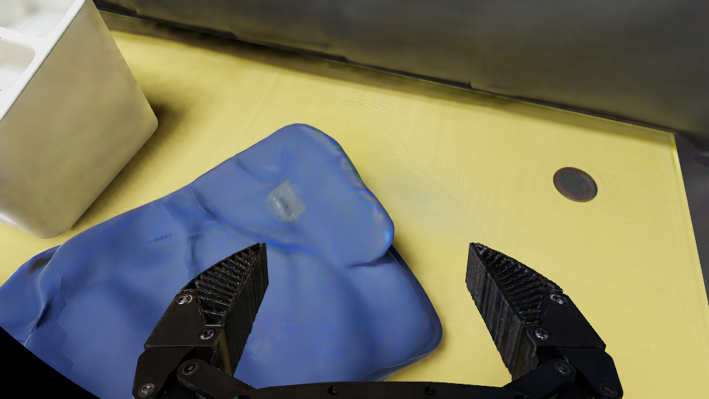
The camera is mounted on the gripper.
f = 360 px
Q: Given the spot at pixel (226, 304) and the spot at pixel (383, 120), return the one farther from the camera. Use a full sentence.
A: Given the spot at pixel (226, 304) and the spot at pixel (383, 120), the farther one from the lens is the spot at pixel (383, 120).
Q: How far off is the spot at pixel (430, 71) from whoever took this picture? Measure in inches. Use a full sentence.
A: By my estimate, the spot at pixel (430, 71) is 20.8 inches from the camera.
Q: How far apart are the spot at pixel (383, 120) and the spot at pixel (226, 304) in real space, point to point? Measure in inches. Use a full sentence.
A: The real-world distance between the spot at pixel (383, 120) and the spot at pixel (226, 304) is approximately 17.4 inches.
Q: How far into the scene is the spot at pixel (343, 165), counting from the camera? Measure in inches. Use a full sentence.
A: Seen from the camera, the spot at pixel (343, 165) lies at a depth of 15.1 inches.
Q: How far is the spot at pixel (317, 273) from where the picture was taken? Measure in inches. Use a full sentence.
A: From the viewpoint of this photo, the spot at pixel (317, 273) is 13.9 inches away.
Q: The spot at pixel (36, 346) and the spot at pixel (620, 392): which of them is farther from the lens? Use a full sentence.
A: Looking at the spot at pixel (36, 346) and the spot at pixel (620, 392), the one further back is the spot at pixel (36, 346).
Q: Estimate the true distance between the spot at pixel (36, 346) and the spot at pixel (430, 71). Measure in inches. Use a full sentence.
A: The actual distance between the spot at pixel (36, 346) and the spot at pixel (430, 71) is close to 21.0 inches.
